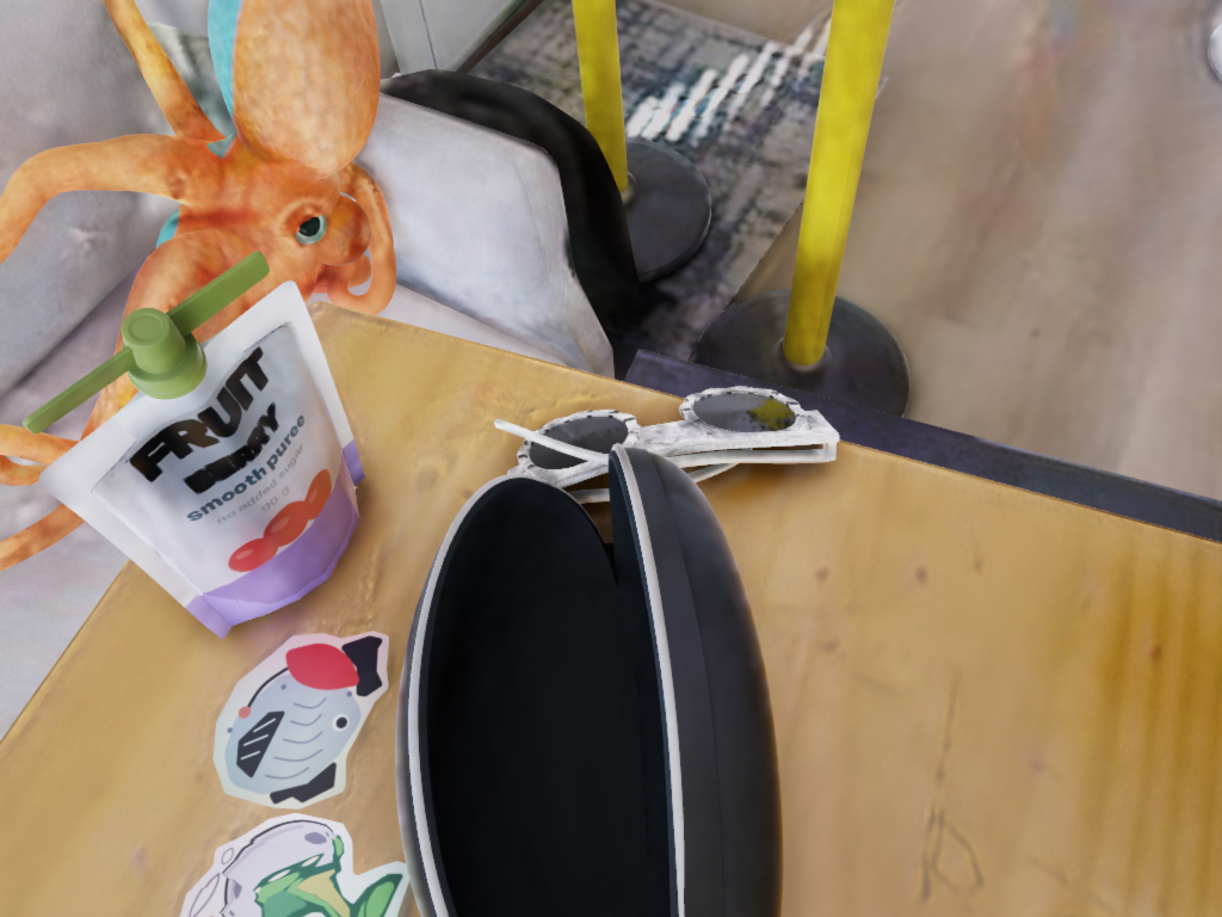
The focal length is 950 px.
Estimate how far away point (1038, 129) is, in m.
1.80
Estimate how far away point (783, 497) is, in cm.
33.5
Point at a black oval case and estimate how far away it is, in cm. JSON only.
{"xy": [545, 656], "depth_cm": 30.1}
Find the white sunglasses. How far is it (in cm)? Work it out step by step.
Location: (539, 456)
Edges: (517, 462), (824, 417)
Size in the image = √((824 − 517)² + (462 − 417)²) = 310 px
Physical size ≈ 10.9 cm
Depth = focal length × physical size / size in the image = 950 × 10.9 / 310 = 33.4 cm
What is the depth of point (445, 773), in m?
0.28
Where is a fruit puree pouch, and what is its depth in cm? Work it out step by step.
Location: (271, 529)
Edges: (132, 561), (341, 403)
Size in the image = √((341 − 132)² + (561 − 403)²) = 262 px
Physical size ≈ 7.9 cm
Depth = focal length × physical size / size in the image = 950 × 7.9 / 262 = 28.6 cm
